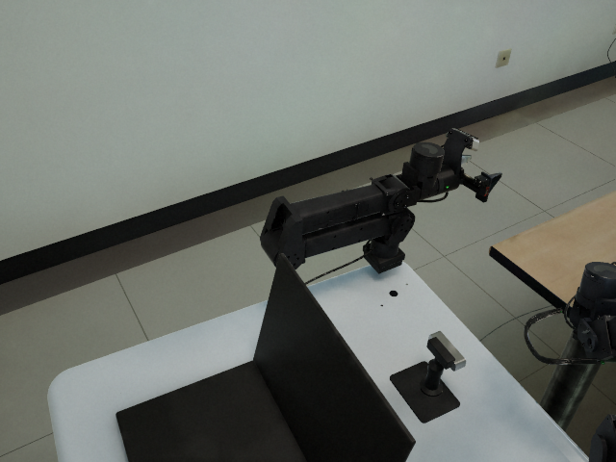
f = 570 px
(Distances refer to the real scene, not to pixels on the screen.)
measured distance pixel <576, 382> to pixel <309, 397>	73 cm.
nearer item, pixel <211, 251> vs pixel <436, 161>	Pixel <436, 161>.
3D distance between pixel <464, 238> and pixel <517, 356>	63 cm.
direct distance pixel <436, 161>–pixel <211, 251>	146 cm.
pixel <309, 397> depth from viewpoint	89 cm.
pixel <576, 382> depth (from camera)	129 cm.
